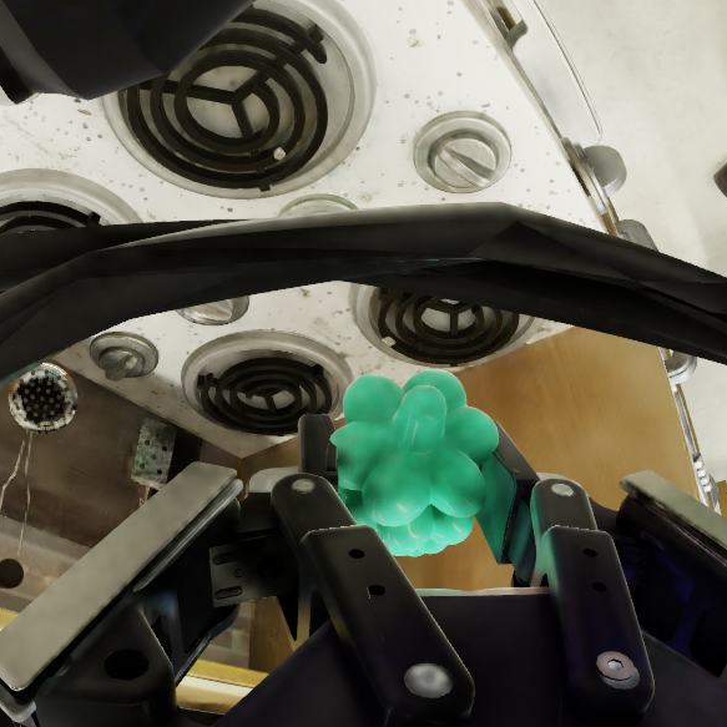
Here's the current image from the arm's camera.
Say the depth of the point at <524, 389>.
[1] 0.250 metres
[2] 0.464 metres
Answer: 2
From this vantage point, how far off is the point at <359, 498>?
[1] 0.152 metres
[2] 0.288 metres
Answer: 1
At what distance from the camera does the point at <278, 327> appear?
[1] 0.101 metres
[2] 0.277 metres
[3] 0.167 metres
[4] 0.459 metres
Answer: 4
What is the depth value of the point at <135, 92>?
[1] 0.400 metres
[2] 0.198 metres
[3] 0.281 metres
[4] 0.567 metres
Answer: 3
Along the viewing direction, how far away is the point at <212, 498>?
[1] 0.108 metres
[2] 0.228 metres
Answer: 1
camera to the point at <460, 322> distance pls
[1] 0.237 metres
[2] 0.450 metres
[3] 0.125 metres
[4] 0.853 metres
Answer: 2
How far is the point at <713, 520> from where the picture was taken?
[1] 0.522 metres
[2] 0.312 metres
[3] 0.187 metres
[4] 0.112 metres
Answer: 4
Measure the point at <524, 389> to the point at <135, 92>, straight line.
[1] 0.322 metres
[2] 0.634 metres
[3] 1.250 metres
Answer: 1
